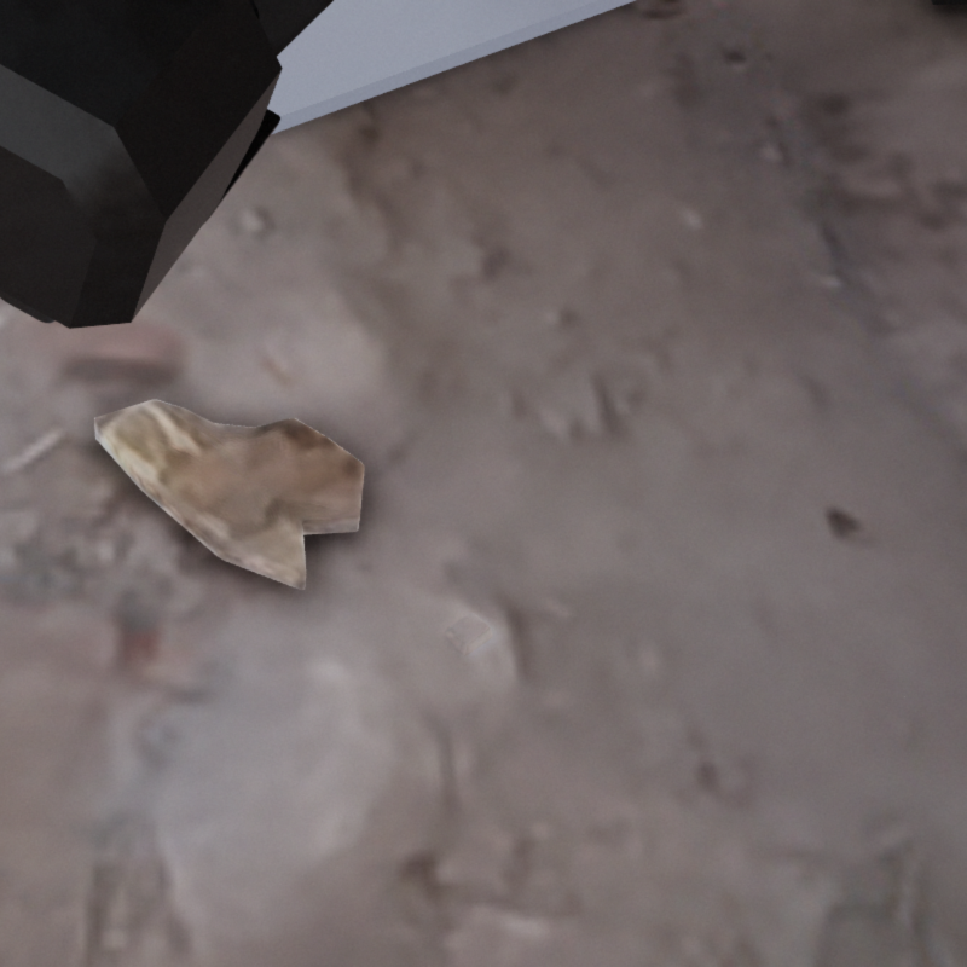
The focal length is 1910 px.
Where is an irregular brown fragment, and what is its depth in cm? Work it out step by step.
Pixel: (225, 472)
Endpoints: (144, 402), (323, 534)
Apparent span = sqrt((323 - 144)**2 + (534 - 402)**2) = 222 px
Actual span ~ 4.9 cm
Depth = focal length * actual span / apparent span = 1910 * 4.9 / 222 = 42.2 cm
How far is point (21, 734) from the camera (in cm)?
37.2
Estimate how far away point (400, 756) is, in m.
0.37
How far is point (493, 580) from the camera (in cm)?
39.9
